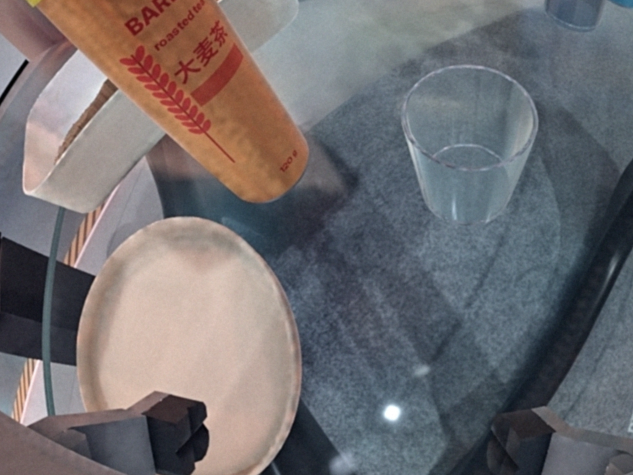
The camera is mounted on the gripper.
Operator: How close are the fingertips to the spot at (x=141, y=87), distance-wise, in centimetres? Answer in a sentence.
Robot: From the end effector fingertips to the spot at (x=141, y=87) it is 15.7 cm.
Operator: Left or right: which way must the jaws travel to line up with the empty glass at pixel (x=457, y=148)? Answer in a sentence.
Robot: In the photo, the empty glass at pixel (x=457, y=148) is found to the right of the gripper.
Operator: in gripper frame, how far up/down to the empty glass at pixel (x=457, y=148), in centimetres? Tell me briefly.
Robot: It's 11.2 cm up in the gripper's frame.
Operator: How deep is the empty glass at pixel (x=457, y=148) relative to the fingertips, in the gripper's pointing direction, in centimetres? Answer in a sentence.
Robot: Counting only the direction the gripper points, the empty glass at pixel (x=457, y=148) is ahead of the jaw tips by 12.4 cm.
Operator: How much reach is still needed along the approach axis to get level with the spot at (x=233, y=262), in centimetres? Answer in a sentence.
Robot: The remaining forward travel before the fingers are even with the spot at (x=233, y=262) is 13.9 cm.
